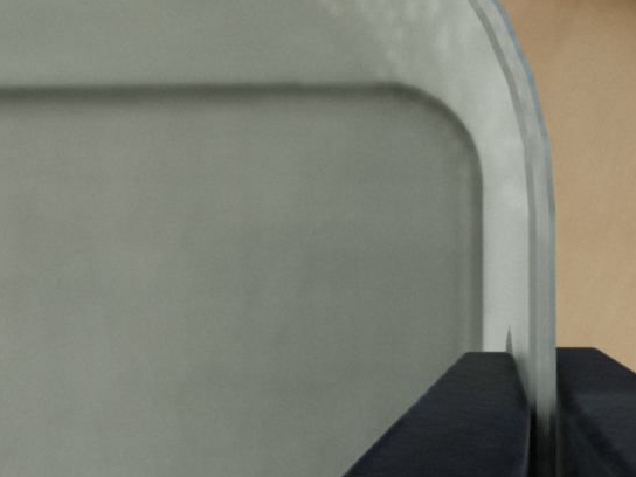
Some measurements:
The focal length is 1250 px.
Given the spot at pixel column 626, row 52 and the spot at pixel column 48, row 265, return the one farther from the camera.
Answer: The spot at pixel column 626, row 52.
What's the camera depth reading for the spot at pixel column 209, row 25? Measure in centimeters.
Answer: 14.6 cm.
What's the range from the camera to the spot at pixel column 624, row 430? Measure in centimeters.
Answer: 8.0 cm.
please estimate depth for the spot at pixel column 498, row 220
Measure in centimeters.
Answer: 12.8 cm.
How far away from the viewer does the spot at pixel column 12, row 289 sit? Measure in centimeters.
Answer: 18.2 cm.
